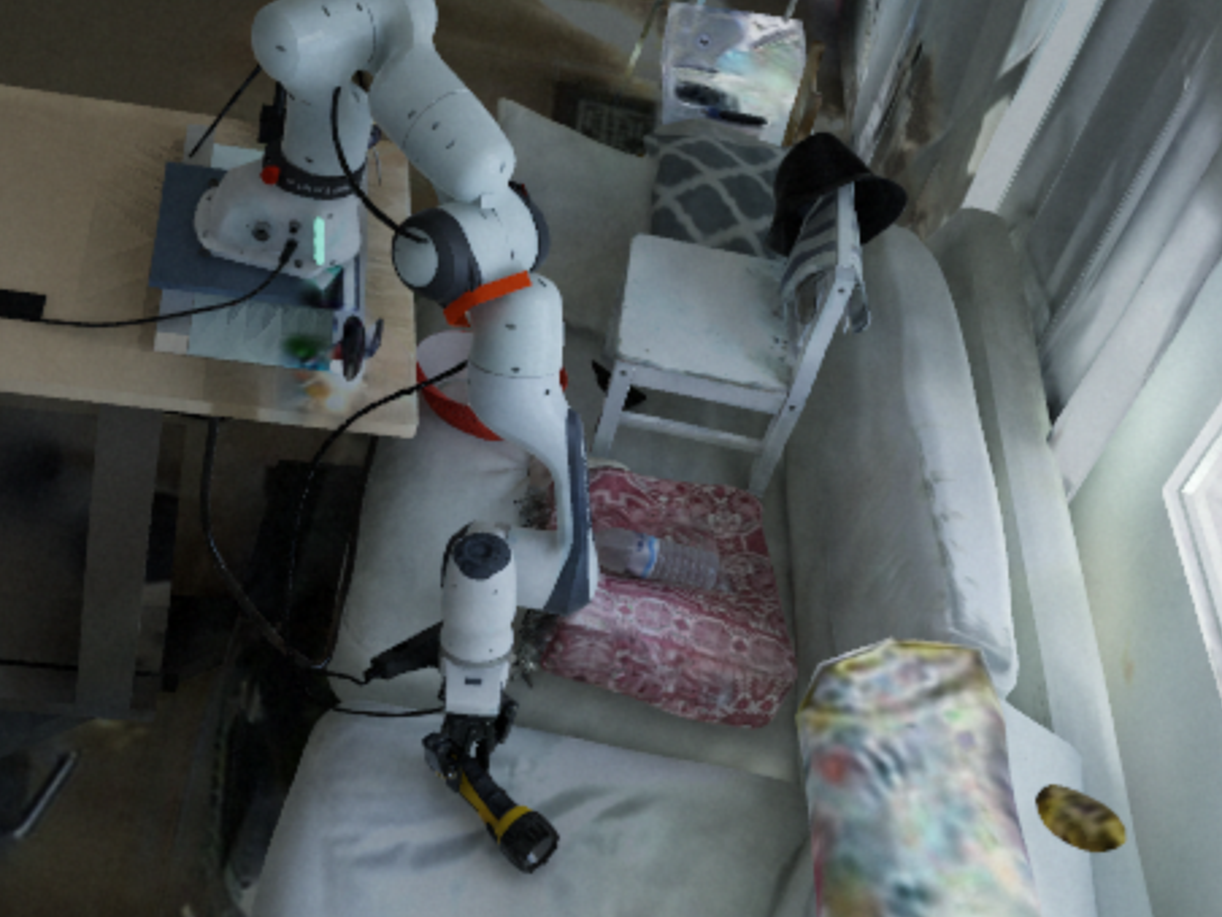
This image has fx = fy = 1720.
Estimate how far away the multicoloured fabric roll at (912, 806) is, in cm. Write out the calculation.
Real size ≈ 21.3 cm
Edges: (808, 816), (1013, 797)
Size in the image = √((1013 − 808)² + (816 − 797)²) = 206 px
Depth = focal length × real size ÷ size in the image = 1720 × 21.3 ÷ 206 = 177.8 cm
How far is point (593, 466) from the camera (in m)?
2.611
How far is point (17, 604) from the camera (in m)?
2.535
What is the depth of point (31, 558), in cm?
256.9
